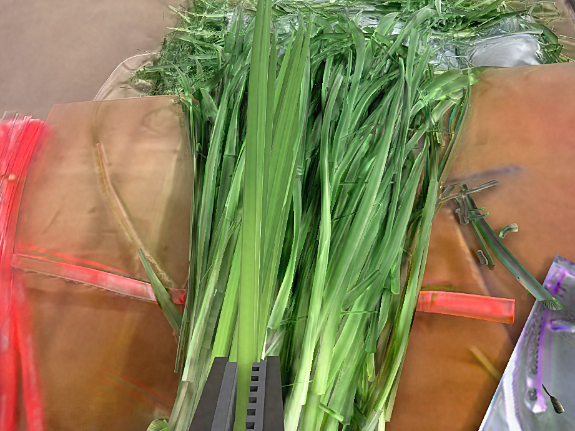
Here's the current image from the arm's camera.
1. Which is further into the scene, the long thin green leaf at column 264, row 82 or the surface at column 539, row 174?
surface at column 539, row 174
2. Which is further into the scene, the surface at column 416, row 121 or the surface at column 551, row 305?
surface at column 416, row 121
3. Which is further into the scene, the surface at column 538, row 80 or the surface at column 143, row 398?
surface at column 538, row 80
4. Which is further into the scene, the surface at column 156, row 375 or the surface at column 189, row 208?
surface at column 189, row 208
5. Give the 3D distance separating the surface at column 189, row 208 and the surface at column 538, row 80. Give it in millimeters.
339
